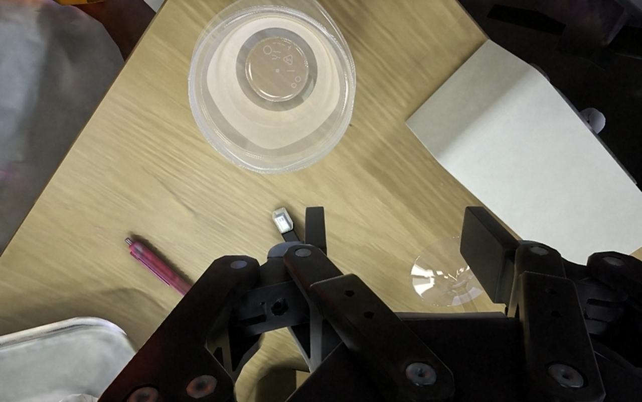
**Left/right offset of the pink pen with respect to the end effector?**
Left 16.4 cm.

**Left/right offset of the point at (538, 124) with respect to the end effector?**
Right 10.2 cm.

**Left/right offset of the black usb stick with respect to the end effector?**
Left 5.5 cm.

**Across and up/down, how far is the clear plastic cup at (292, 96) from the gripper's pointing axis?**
Left 4.8 cm, then up 3.6 cm.

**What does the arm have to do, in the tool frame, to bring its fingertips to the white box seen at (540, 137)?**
Right 10.5 cm, then up 1.6 cm, then forward 9.0 cm.

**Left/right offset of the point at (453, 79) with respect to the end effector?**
Right 6.2 cm.

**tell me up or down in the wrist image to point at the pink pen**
Down.

